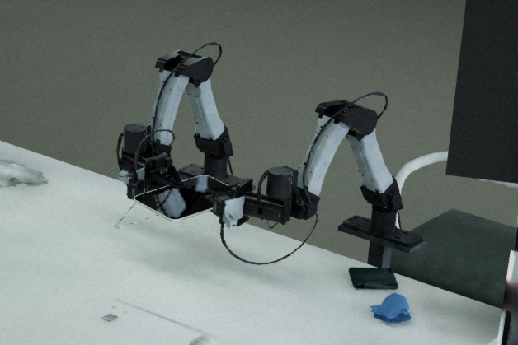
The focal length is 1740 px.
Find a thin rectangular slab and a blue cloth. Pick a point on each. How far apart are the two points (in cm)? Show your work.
Thin rectangular slab: pixel (188, 198), depth ~ 411.1 cm
Blue cloth: pixel (397, 304), depth ~ 394.9 cm
Difference across the image ~ 53.7 cm
Depth difference = 411.1 - 394.9 = 16.2 cm
Distance = sqrt(difference across the image**2 + depth difference**2) = sqrt(53.7**2 + 16.2**2) = 56.1 cm
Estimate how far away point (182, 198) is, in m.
4.110
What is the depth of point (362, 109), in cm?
407.1
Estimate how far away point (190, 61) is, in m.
4.313
